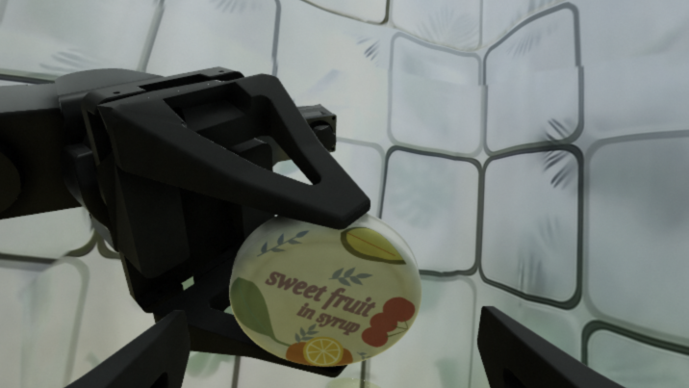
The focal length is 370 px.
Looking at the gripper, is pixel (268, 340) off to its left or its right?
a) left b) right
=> a
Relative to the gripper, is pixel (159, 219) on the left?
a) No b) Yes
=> b
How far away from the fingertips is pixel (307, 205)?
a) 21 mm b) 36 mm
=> b
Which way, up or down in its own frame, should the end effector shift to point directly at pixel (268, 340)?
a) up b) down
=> b
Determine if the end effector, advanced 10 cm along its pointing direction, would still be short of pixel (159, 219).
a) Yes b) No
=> b
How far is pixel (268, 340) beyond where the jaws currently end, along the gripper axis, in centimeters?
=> 0.9 cm.
